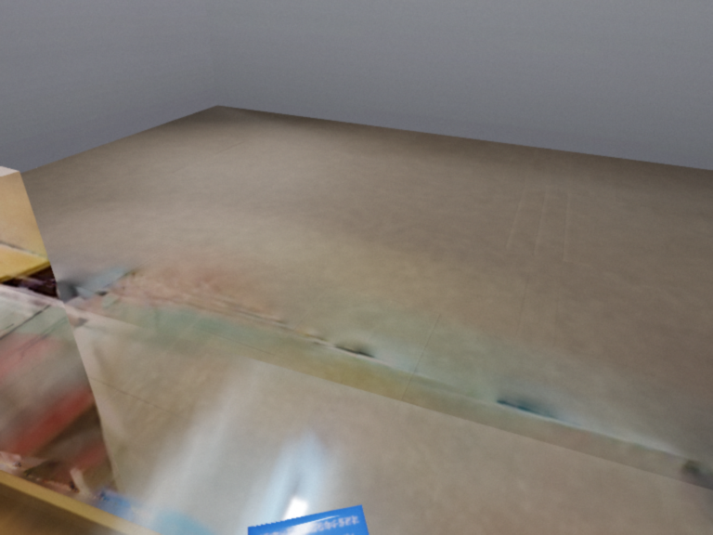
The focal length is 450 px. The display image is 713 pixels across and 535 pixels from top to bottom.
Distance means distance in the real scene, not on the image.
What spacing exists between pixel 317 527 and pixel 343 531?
0.011m

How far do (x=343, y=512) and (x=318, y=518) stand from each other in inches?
0.45

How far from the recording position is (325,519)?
0.650 feet

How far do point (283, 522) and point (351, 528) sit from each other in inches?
1.17

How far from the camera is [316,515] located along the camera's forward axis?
199 millimetres

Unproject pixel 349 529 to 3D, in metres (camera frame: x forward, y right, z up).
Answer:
(0.195, -0.003, -0.113)

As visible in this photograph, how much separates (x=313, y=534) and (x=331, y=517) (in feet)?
0.035

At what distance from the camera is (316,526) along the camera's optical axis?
0.196 metres

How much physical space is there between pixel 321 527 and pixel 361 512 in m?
0.019

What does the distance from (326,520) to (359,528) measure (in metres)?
0.015

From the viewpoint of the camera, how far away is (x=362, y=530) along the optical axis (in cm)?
19.5

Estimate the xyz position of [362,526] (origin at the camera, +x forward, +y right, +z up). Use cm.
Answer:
(19.6, 0.3, -11.3)

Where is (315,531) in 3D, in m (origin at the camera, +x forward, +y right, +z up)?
(0.194, -0.018, -0.113)

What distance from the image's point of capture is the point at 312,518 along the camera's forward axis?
0.198m

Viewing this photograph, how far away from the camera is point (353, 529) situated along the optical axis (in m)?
0.195

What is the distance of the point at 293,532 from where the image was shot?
193 mm

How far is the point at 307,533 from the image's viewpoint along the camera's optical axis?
0.193 metres

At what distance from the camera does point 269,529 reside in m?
0.193
